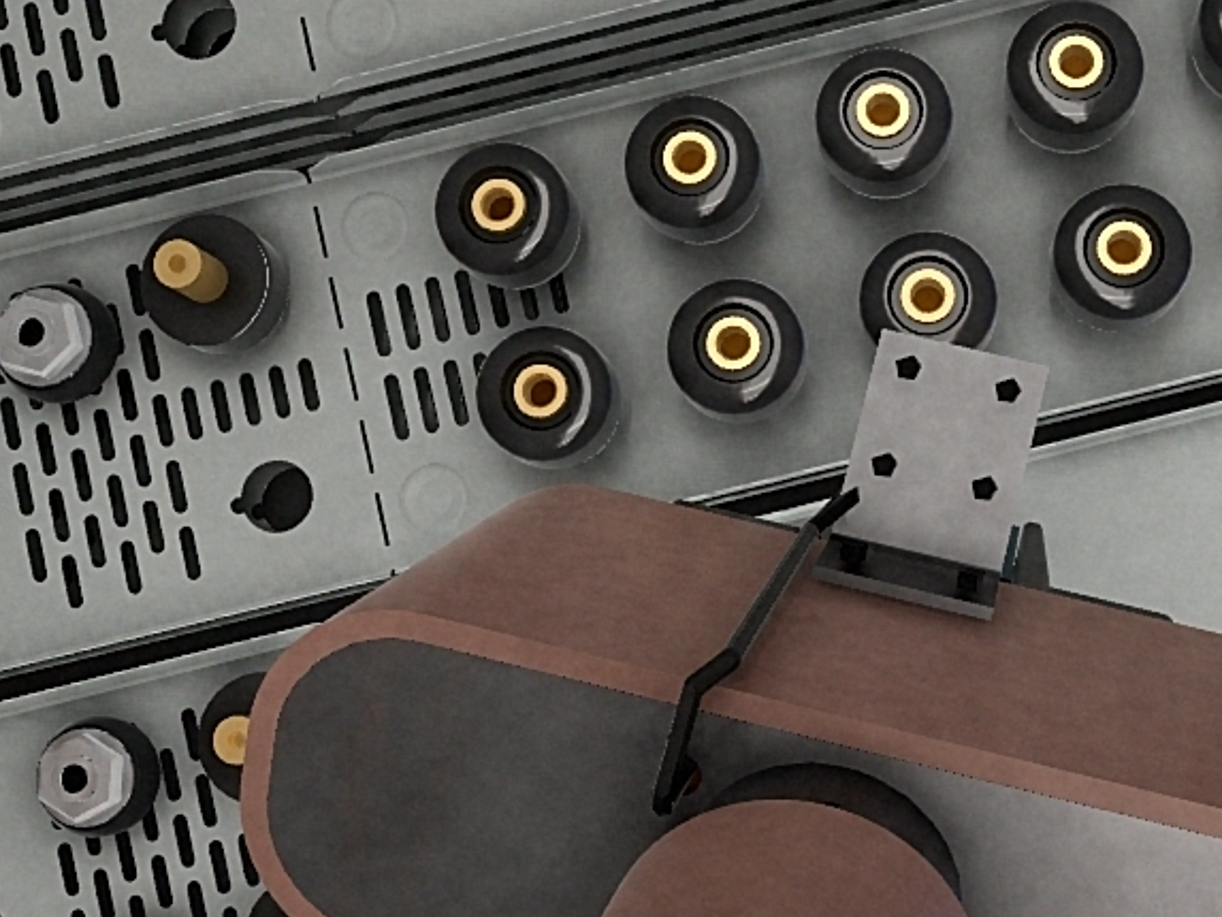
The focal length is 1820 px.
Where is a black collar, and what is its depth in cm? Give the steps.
Location: (69, 369)
Opposite edges: (56, 281), (56, 403)
Size in the image = 403 - 281 = 122 px
Physical size: about 3.0 cm
Depth = focal length * physical size / size in the image = 1820 * 3.0 / 122 = 44.8 cm
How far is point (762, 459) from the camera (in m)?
0.44
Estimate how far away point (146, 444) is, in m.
0.45
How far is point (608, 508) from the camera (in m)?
0.28
